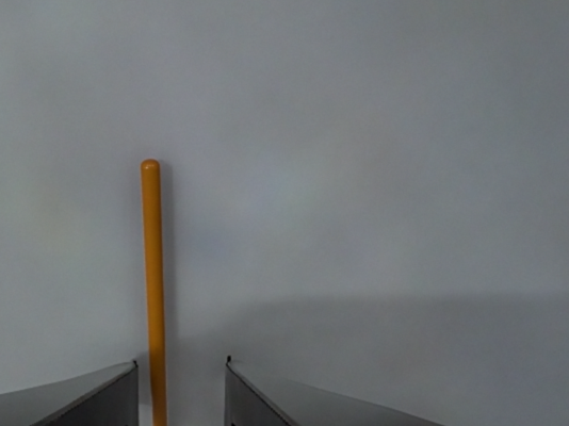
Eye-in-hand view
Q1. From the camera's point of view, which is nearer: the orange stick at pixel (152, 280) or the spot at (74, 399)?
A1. the spot at (74, 399)

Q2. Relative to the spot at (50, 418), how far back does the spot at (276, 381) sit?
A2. 0.032 m

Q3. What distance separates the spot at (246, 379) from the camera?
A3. 0.082 m

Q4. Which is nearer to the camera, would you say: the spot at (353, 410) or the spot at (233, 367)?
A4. the spot at (353, 410)

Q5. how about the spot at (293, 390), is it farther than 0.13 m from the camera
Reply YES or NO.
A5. NO

